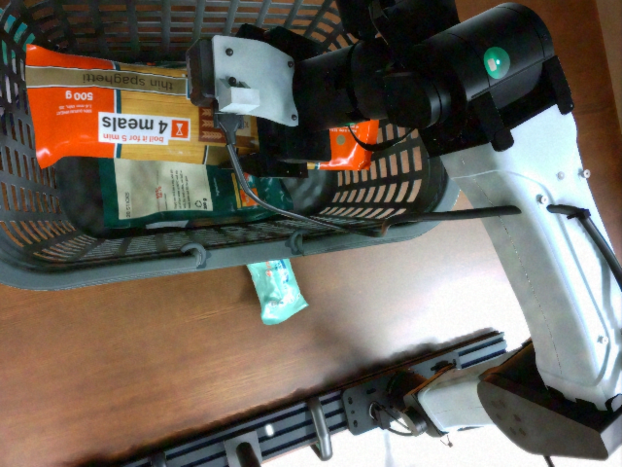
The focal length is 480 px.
What's the 3D distance the spot at (202, 432) to the mint green packet @ (280, 301)?
Options: 20.9 cm | 9.9 cm

20.9 cm

What's the 3D distance the spot at (86, 205) to the spot at (427, 291)?
Options: 51.4 cm | 10.2 cm | 17.5 cm | 30.0 cm

51.4 cm

What's the 3D distance the spot at (171, 53) to the spot at (171, 80)?
Options: 23.4 cm | 12.2 cm

23.4 cm

What's the 3D distance the spot at (584, 249) to the spot at (555, 305)?
Options: 2.2 cm | 3.8 cm

3.8 cm

What's the distance to the mint green packet @ (280, 301) from the camera position?
Options: 39.5 cm | 66.5 cm

66.5 cm

For this image, is the spot at (427, 291) less than 150 cm away from the camera?
Options: Yes | No

Yes

How far does the spot at (202, 432) lie from the point of view of this shot?
Options: 125.3 cm | 66.4 cm

66.4 cm

